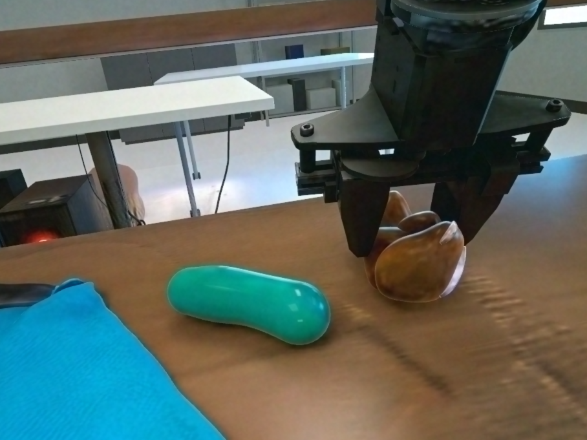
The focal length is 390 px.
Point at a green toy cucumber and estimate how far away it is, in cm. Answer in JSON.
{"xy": [276, 306], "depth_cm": 14.7}
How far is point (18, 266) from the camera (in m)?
0.243
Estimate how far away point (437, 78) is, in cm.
11.6
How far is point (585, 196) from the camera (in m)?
0.254
